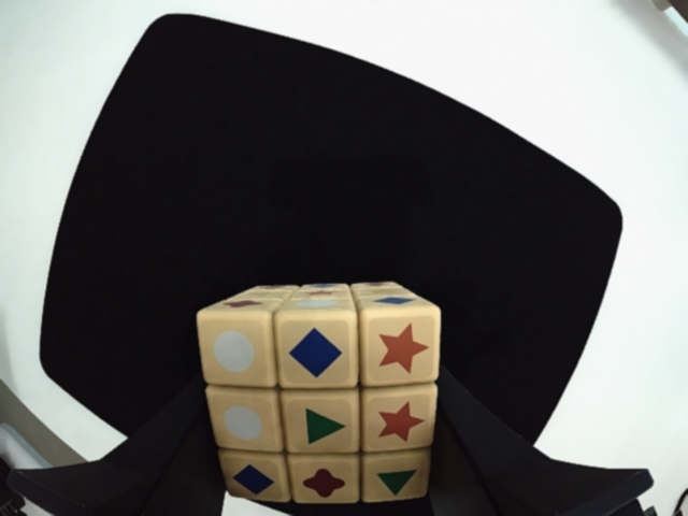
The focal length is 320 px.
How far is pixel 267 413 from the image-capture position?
0.068 metres

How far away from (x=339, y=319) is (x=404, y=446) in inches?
1.48

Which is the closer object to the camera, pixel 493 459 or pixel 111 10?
pixel 493 459

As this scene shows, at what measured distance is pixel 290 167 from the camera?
156 mm

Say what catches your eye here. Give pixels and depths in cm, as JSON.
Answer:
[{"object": "multicoloured cube", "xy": [313, 372], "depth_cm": 6.8}]

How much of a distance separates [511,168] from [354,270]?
107 millimetres

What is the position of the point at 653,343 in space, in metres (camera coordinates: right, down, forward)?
(0.263, 0.073, 0.170)

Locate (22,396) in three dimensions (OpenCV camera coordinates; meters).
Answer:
(-0.300, 0.129, 0.163)

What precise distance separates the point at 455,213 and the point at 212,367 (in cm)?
13.7

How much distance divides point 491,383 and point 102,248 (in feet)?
0.817

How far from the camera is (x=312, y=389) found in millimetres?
69

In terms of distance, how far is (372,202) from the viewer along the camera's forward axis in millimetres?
157

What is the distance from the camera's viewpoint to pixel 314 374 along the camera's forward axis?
6.8 cm

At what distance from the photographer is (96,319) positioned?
0.515ft

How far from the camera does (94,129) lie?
153 mm

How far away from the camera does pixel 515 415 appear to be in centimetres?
16.3

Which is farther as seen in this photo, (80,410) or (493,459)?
(80,410)

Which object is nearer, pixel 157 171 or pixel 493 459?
pixel 493 459
